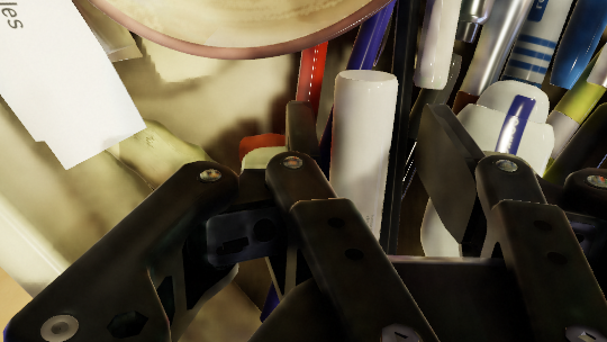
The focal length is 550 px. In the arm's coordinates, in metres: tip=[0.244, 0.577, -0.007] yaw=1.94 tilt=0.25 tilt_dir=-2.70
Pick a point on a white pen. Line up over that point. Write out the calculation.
White pen: at (432, 55)
Where the gripper would land: (361, 126)
Gap right in the image ≈ 0.019 m
Gap up in the image ≈ 0.023 m
Image right, in the arm's axes = (cos(yaw), sin(yaw)) = (cos(1.94), sin(1.94)) = (-0.361, 0.933)
Image up, in the arm's axes = (-sin(yaw), cos(yaw)) = (-0.933, -0.361)
Move = gap right × image right + gap up × image up = 0.019 × (-0.361, 0.933) + 0.023 × (-0.933, -0.361) = (-0.028, 0.009) m
Goal = tip + move = (0.244, 0.577) + (-0.028, 0.009) = (0.216, 0.586) m
Distance to move = √((-0.028)² + 0.009²) = 0.029 m
Lined up already (within 0.02 m)? 0.029 ≥ 0.02, so no
